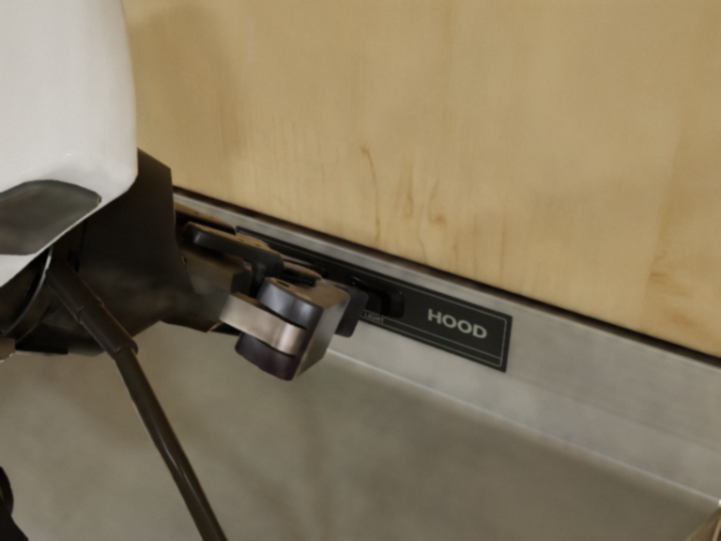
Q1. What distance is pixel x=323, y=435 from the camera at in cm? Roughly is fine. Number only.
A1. 40

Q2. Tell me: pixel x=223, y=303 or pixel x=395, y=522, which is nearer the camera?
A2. pixel x=223, y=303

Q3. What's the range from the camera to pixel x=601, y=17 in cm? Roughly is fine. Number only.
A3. 28

